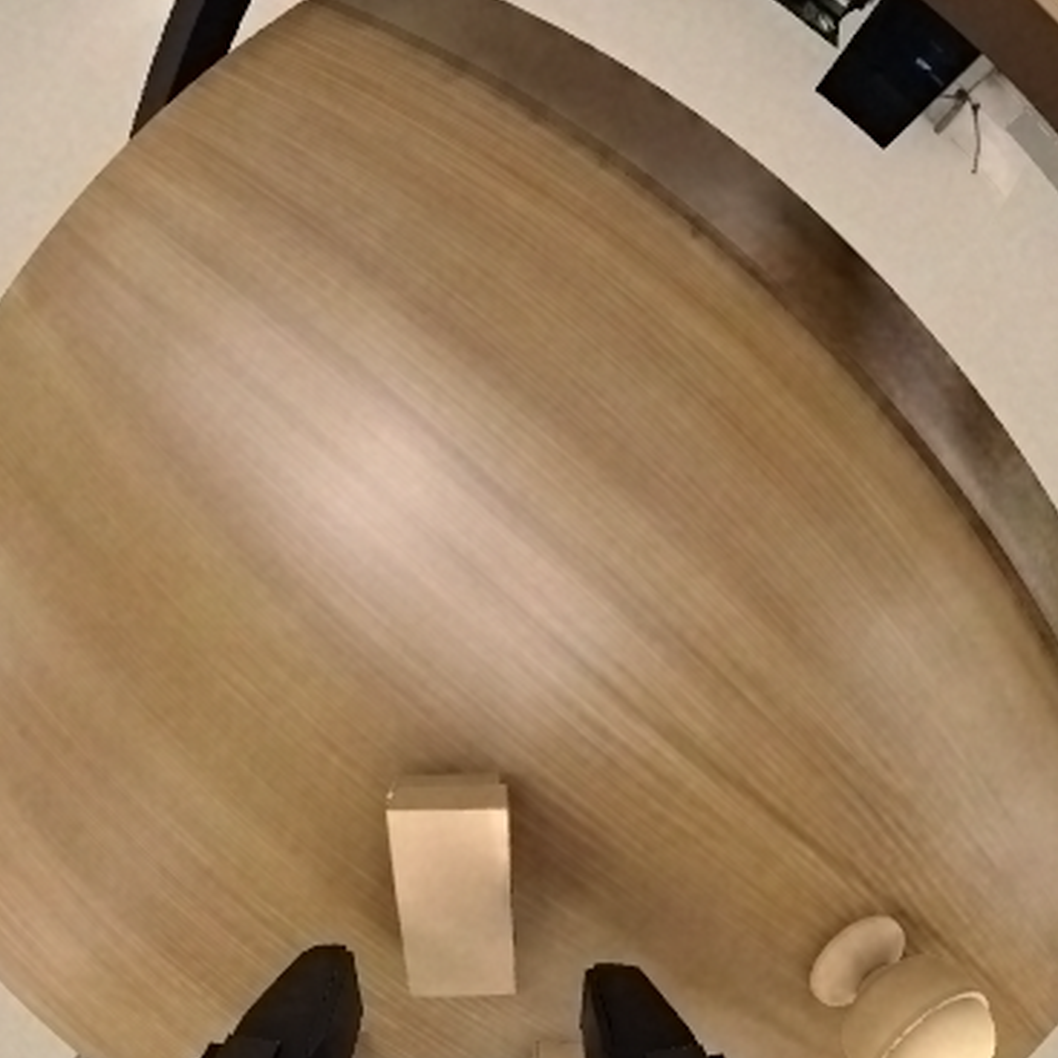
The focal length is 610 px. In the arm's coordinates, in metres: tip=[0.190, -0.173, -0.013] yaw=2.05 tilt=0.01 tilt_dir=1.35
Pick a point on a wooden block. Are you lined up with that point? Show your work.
Wooden block: at (451, 932)
Going straight down, the gripper lands at: (472, 933)
Error right in the picture ≈ -0.006 m
Error up in the picture ≈ 0.000 m
Picture right, in the arm's axes = (cos(yaw), sin(yaw)) = (cos(2.05), sin(2.05)) = (-0.461, 0.887)
Picture up, in the arm's axes = (-sin(yaw), cos(yaw)) = (-0.887, -0.461)
Move = error right × picture right + error up × picture up = -0.006 × (-0.461, 0.887) + 0.000 × (-0.887, -0.461) = (0.003, -0.005) m
Goal = tip + move = (0.190, -0.173) + (0.003, -0.005) = (0.193, -0.178) m
Length of the move = √(0.003² + (-0.005)²) = 0.006 m
Lined up (within 0.02 m)? 0.006 < 0.02, so yes
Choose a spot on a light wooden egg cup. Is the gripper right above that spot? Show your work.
Light wooden egg cup: at (840, 972)
Going straight down, the gripper lands at: (472, 933)
Error right in the picture ≈ 0.131 m
Error up in the picture ≈ -0.050 m
Picture right, in the arm's axes = (cos(yaw), sin(yaw)) = (cos(2.05), sin(2.05)) = (-0.461, 0.887)
Picture up, in the arm's axes = (-sin(yaw), cos(yaw)) = (-0.887, -0.461)
Move = error right × picture right + error up × picture up = 0.131 × (-0.461, 0.887) + (-0.050) × (-0.887, -0.461) = (-0.016, 0.139) m
Goal = tip + move = (0.190, -0.173) + (-0.016, 0.139) = (0.174, -0.034) m
Length of the move = √((-0.016)² + 0.139²) = 0.140 m
Lined up (within 0.02 m)? 0.140 ≥ 0.02, so no
